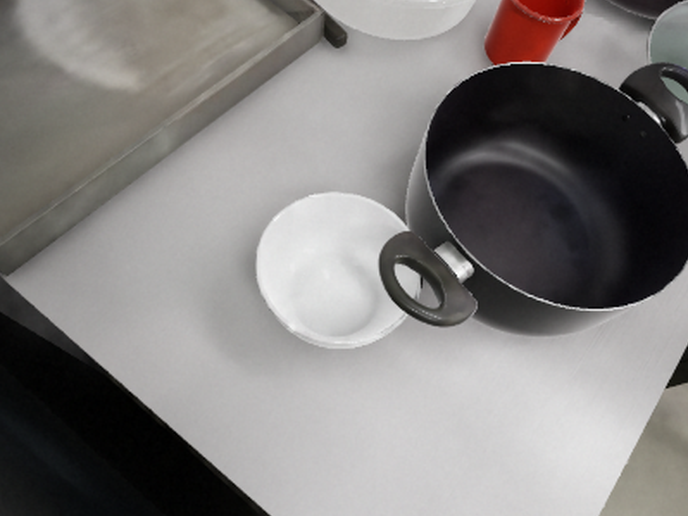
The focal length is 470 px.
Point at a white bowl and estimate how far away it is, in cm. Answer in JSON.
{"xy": [335, 251], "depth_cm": 44.0}
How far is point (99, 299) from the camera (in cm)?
40.7
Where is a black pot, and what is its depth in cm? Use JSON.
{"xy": [595, 199], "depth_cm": 51.3}
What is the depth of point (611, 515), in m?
1.334
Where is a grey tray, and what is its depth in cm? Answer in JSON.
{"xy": [114, 85], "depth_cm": 47.7}
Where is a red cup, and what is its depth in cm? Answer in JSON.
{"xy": [545, 11], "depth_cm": 56.4}
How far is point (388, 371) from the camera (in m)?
0.425
